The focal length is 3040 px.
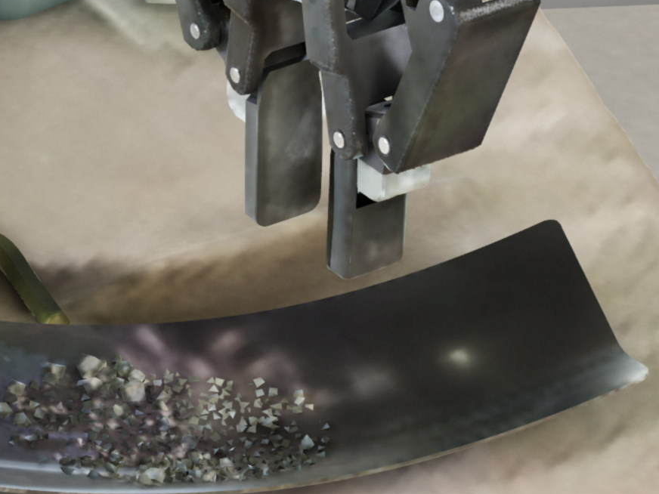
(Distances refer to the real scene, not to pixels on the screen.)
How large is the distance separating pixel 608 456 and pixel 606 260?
121 mm

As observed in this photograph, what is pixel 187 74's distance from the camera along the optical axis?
50.68 inches

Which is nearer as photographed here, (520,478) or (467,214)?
(520,478)

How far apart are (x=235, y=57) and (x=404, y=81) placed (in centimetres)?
7.5

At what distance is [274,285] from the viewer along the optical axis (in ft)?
3.83

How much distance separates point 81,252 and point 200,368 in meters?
0.10

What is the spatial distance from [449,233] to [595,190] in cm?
6.9

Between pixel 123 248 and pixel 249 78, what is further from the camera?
pixel 123 248

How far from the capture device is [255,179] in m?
0.83

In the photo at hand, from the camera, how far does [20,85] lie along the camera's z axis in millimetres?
1274

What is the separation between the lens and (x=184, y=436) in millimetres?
1079

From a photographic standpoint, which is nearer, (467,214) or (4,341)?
(4,341)

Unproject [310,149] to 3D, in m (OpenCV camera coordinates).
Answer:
(-0.005, -0.027, 0.833)

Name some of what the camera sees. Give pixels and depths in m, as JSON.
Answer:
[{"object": "dark tray", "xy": [214, 433], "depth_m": 1.081}]

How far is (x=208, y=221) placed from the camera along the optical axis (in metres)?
1.20

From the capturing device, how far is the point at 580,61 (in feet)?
9.12

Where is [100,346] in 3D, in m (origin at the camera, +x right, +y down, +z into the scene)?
(-0.083, 0.036, 1.105)

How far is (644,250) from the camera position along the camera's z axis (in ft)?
3.92
